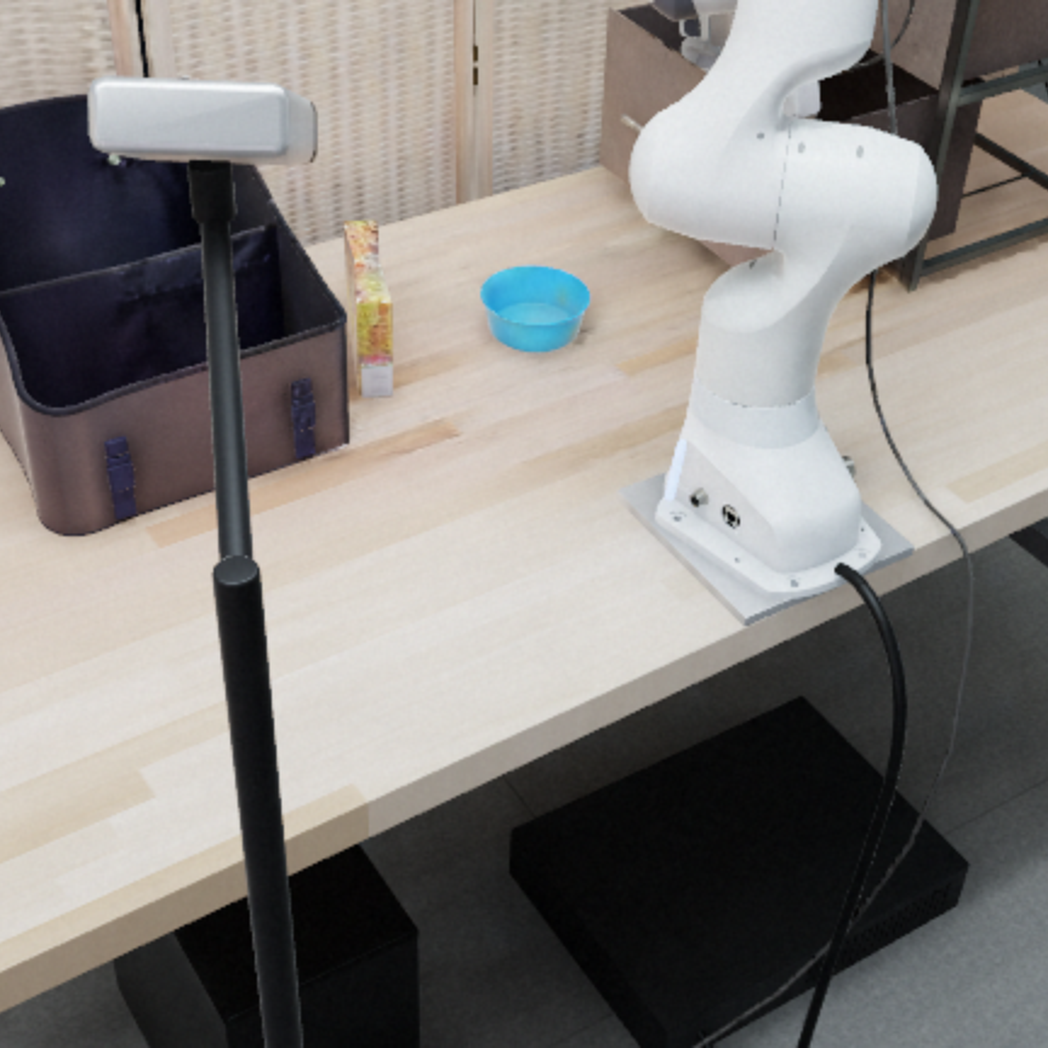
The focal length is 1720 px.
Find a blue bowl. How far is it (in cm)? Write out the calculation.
Position in the image: (537, 321)
Edge pixels: (485, 308), (586, 308)
Size in pixels = 586 − 485 = 101 px
Physical size ≈ 11.0 cm
Depth = focal length × physical size / size in pixels = 1720 × 11.0 / 101 = 187.3 cm
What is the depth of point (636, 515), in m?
1.63
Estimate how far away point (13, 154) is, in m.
1.71
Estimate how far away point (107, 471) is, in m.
1.51
